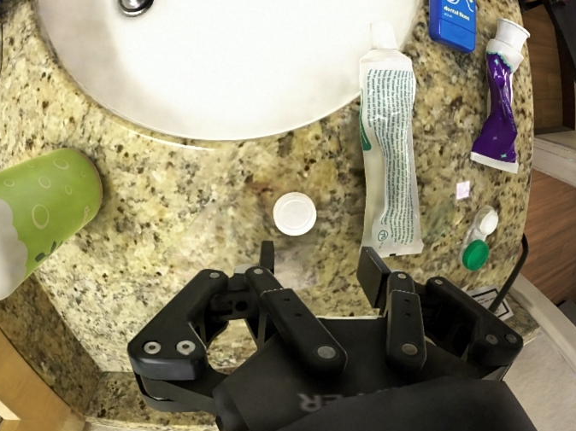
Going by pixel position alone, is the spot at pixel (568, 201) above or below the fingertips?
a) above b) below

a

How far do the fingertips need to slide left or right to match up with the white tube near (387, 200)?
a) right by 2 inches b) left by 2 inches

a

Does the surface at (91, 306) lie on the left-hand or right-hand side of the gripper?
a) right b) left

b

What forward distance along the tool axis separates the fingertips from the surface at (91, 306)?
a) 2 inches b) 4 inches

a

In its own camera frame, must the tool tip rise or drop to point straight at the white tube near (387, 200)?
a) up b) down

a

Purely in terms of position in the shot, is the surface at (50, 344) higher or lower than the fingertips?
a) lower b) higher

a

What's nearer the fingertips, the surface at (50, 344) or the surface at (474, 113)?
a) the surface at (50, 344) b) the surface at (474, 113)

b

